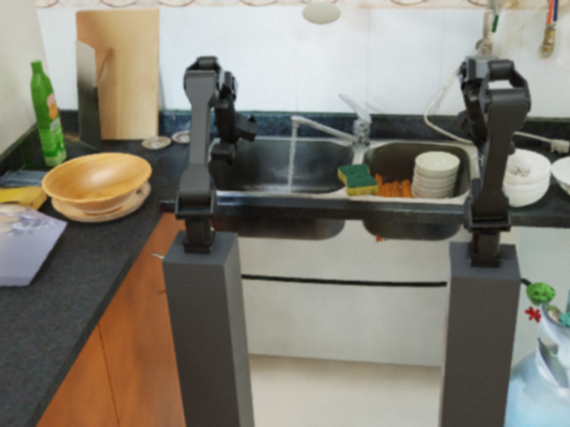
the spot at pixel column 190, row 418 distance from lens - 1.94 m.
dist the wooden bowl at pixel column 79, row 189 to the spot at pixel column 184, row 397 - 0.58 m.
estimated depth of the green dish soap bottle at pixel column 50, row 111 - 2.12 m.
the spot at pixel column 190, row 418 → the green dish soap bottle at pixel column 50, row 111 length - 0.89 m.
camera range to the wooden bowl at pixel column 79, row 189 - 1.97 m.
Euclidean the spot at pixel column 370, row 165–the spot at pixel column 235, row 307 - 0.63 m.
